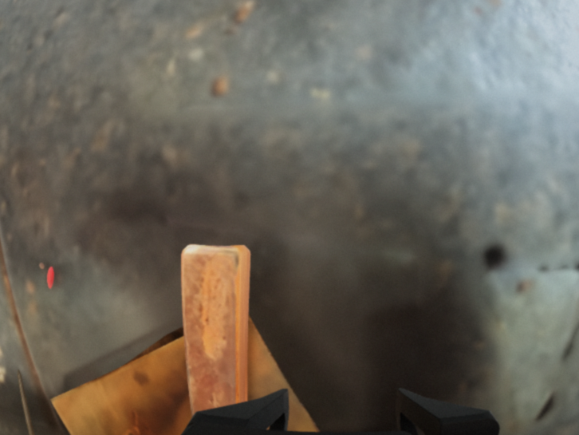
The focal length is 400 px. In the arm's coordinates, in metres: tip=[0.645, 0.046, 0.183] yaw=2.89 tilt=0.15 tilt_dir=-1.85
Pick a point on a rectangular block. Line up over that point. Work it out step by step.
Rectangular block: pixel (222, 292)
Where the gripper would land: (340, 324)
Gap right in the image: about -0.080 m
Gap up in the image: about 0.043 m
Image right, in the arm's axes = (cos(yaw), sin(yaw)) = (cos(2.89), sin(2.89)) = (-0.969, 0.249)
Image up, in the arm's axes = (-sin(yaw), cos(yaw)) = (-0.249, -0.969)
Move = gap right * image right + gap up * image up = -0.080 * (-0.969, 0.249) + 0.043 * (-0.249, -0.969) = (0.067, -0.062) m
New position = tip + move = (0.645, 0.046) + (0.067, -0.062) = (0.712, -0.016) m
Distance to move = sqrt(0.067^2 + (-0.062)^2) = 0.091 m
Lined up before the move (within 0.02 m)? 0.091 >= 0.02, so no
